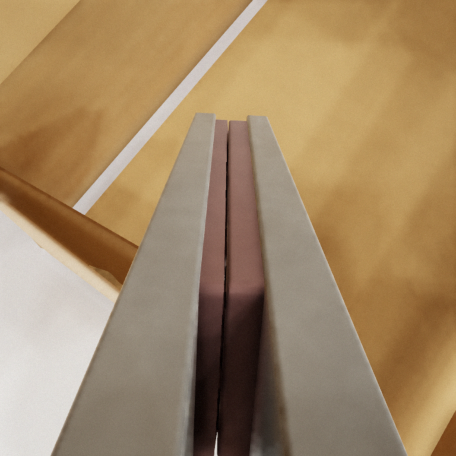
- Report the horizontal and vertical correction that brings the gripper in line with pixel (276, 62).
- It needs 16 millimetres to the right and 4 millimetres up.
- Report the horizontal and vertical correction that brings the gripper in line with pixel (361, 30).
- It needs 46 millimetres to the right and 13 millimetres up.
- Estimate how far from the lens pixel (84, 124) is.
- Maybe 143 millimetres.
